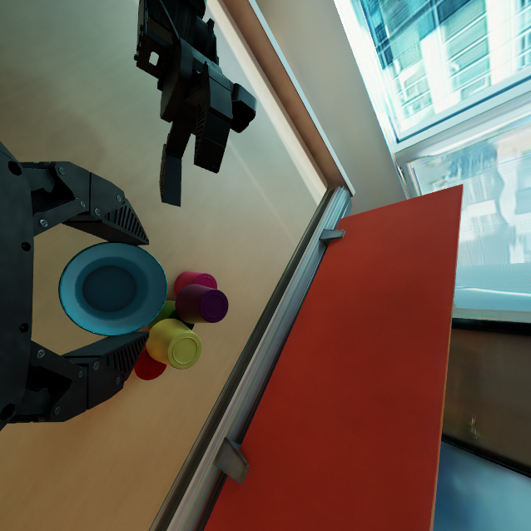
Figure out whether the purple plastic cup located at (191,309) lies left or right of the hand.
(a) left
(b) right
(b)
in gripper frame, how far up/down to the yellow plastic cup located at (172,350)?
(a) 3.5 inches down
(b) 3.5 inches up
(a)
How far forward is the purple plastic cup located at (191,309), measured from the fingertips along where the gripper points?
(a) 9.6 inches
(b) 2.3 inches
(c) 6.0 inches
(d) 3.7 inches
(c)
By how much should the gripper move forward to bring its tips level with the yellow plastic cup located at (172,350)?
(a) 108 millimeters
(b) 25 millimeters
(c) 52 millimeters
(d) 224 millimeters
(a)
